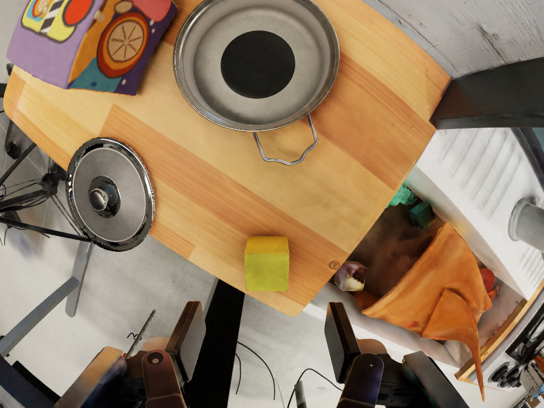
(1) Is my end effector aligned on the yellow block located at (273, 267) inside 2 centimeters? Return a boolean.
Solution: True
(2) From the jaws, how far left or right is the orange cloth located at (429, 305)? Round it.
Solution: Right: 19 centimeters
(3) Figure out the three-component gripper-frame offset to the pot lid. Round it.
Solution: Left: 13 centimeters, up: 6 centimeters, forward: 6 centimeters
(4) In this wrist-cam shot, is the spot at pixel (170, 136) on the left or the right side of the fingers?
Solution: Left
(5) Does the spot at pixel (258, 180) lie closer than 20 centimeters to the tips of the claw? Return a boolean.
Solution: True
(6) How much approach distance remains between the fingertips and the orange cloth? Round it.
Solution: About 9 centimeters
(7) In this camera frame, is the spot at pixel (273, 135) above or below where the gripper is pointing, i.e. should it move up or down?
Solution: Up
(8) Advance the TCP 2 centimeters along its approach direction: would it remain short of the yellow block located at (273, 267)? Return a boolean.
Solution: True
